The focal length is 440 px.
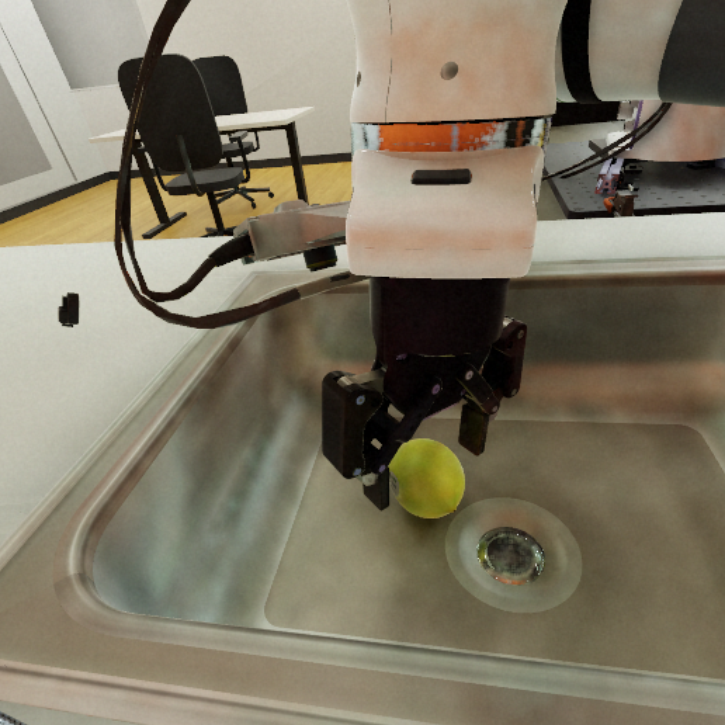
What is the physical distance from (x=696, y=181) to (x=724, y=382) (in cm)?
40.3

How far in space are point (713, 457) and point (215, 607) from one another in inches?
15.01

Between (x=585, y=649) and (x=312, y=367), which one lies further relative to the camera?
(x=312, y=367)

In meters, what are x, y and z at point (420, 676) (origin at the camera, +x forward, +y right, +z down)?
(0.128, 0.019, 0.101)

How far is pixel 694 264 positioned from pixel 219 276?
41.6cm

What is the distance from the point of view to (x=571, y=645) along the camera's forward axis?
0.744ft

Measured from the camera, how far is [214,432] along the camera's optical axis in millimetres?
302

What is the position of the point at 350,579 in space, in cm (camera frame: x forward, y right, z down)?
(27.5, -0.8, 14.7)

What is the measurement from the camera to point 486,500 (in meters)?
0.319

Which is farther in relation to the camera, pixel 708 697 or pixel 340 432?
pixel 340 432

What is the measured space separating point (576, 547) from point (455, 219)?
0.245 meters

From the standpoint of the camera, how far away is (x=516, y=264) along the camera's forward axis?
5.85 inches

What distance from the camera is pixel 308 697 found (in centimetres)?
12.6

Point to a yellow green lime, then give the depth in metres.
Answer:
[432,478], 0.283 metres

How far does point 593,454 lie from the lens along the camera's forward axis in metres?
0.344

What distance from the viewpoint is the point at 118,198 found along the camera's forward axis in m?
0.231

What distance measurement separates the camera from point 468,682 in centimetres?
12.5

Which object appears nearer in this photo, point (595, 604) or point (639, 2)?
point (639, 2)
